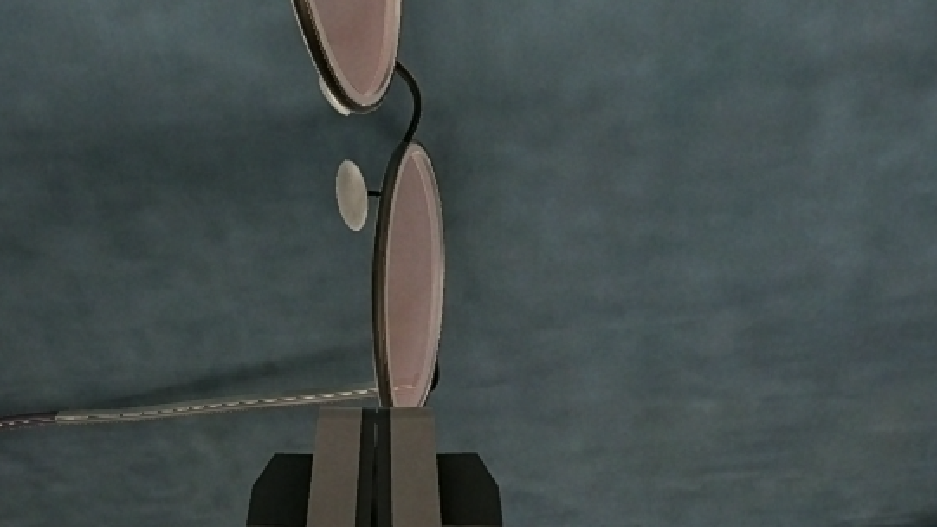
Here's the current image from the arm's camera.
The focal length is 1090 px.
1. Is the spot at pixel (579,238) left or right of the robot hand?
Right
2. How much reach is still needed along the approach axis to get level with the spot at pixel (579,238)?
10.0 cm
